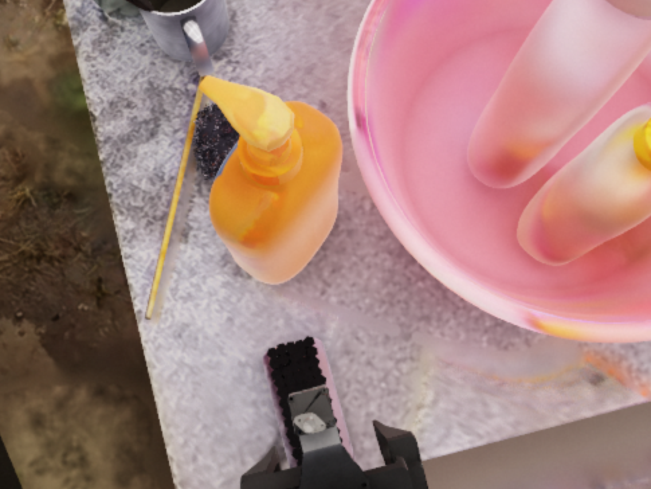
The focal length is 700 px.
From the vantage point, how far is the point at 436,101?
2.122 feet

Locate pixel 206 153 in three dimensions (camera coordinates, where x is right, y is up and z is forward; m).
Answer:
(-0.105, 0.079, 0.610)

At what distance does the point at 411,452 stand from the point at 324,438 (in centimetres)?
7.9

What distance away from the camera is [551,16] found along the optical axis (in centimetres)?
43.4

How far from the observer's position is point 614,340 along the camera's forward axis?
0.471 meters

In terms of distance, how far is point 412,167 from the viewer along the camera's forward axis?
24.97 inches

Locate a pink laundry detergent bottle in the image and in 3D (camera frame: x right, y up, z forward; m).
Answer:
(577, 63), at (0.151, 0.108, 0.428)

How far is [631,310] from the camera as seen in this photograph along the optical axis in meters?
0.508

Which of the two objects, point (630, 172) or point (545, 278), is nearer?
point (630, 172)

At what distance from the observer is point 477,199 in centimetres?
62.8

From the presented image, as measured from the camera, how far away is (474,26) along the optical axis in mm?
640

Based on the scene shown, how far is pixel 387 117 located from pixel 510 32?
0.167m

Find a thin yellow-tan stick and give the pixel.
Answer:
[156,274]

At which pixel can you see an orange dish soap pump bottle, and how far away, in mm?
[274, 160], 397 mm

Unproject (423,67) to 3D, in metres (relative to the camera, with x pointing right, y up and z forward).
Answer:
(0.088, 0.159, 0.635)

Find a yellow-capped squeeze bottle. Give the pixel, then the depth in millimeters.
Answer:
(628, 183), 436 millimeters

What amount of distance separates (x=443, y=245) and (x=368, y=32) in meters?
0.201

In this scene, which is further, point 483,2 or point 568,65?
point 483,2

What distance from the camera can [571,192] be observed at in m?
0.472

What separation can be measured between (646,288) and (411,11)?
284mm

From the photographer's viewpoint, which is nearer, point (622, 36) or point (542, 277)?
point (622, 36)
